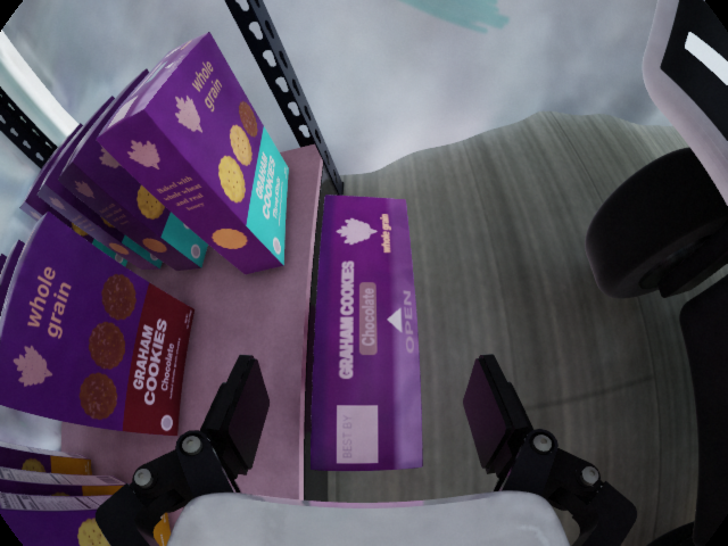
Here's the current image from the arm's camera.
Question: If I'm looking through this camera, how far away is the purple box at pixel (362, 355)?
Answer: About 12 cm.

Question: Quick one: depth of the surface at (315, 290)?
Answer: About 29 cm.

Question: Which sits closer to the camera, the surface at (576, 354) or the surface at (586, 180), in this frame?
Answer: The surface at (576, 354).

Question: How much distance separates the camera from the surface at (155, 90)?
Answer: About 12 cm.

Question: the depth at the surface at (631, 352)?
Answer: About 24 cm.

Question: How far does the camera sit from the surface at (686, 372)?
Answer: About 20 cm.

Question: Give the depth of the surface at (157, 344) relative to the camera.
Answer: About 23 cm.

